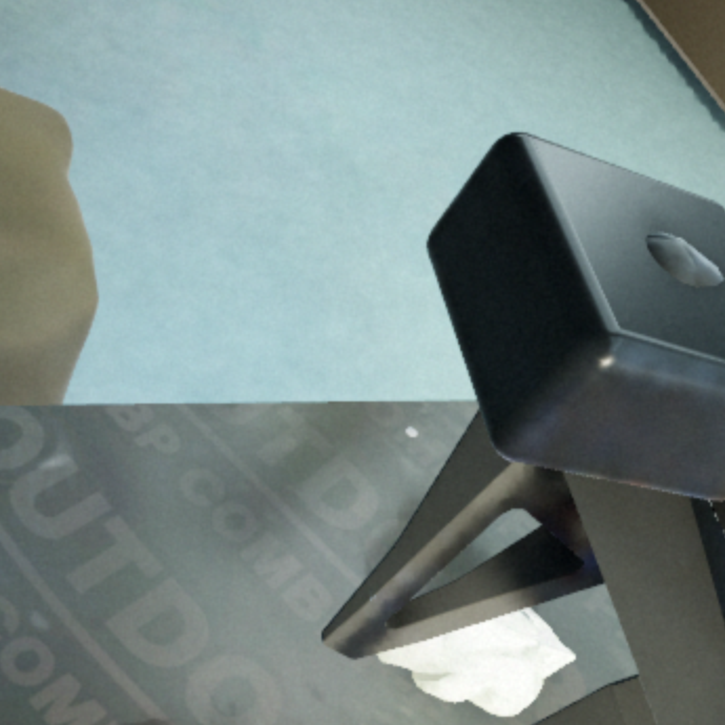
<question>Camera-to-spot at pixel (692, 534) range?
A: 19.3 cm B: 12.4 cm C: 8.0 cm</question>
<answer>A</answer>
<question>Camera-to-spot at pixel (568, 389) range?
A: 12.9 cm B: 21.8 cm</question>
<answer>A</answer>
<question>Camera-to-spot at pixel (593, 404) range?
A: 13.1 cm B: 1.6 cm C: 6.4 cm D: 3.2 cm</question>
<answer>A</answer>
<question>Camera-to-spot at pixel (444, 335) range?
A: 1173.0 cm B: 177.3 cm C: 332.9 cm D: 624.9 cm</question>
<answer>B</answer>
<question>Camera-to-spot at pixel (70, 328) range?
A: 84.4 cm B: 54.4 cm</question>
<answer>A</answer>
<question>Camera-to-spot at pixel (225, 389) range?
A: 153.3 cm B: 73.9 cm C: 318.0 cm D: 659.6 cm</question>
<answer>A</answer>
